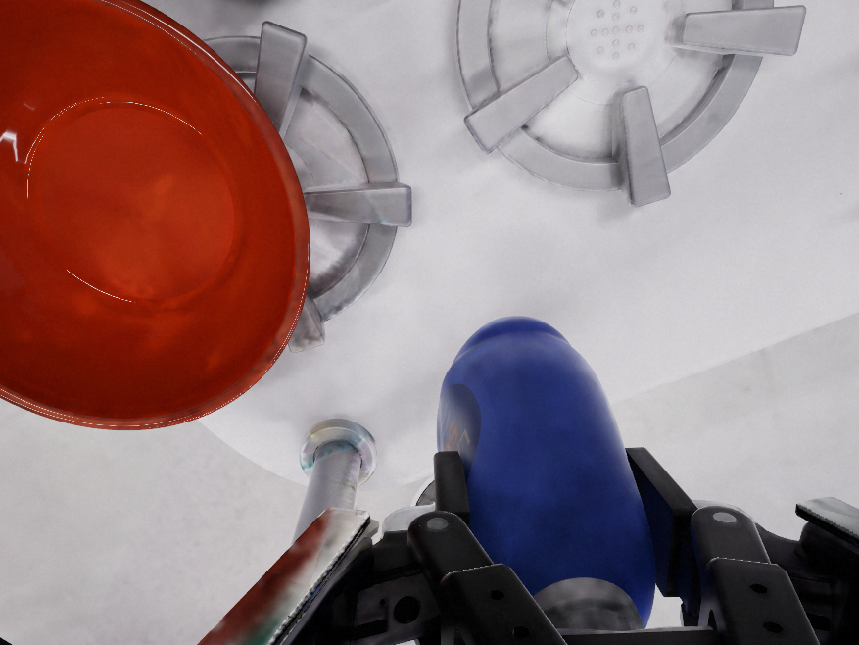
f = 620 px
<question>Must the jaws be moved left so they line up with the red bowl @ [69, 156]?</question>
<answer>yes</answer>
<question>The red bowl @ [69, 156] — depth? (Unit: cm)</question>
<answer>25.6</answer>
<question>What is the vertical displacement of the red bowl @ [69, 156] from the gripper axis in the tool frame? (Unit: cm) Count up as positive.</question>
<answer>9.0</answer>
